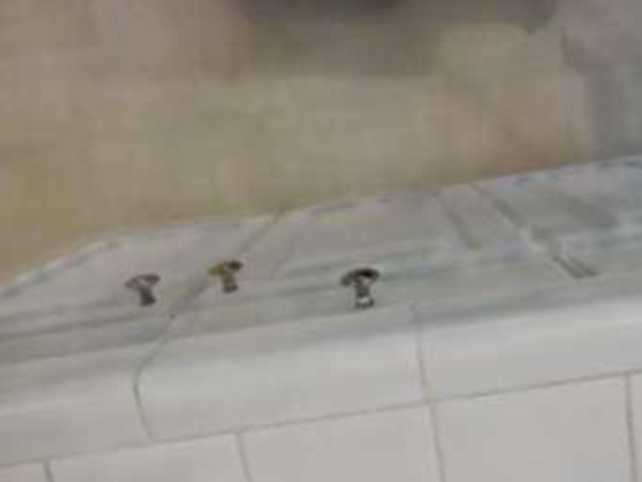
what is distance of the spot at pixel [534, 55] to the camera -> About 119.2 centimetres.
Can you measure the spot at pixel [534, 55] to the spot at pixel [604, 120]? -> About 18.3 centimetres.
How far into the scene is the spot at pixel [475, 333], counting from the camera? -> About 34.9 centimetres.
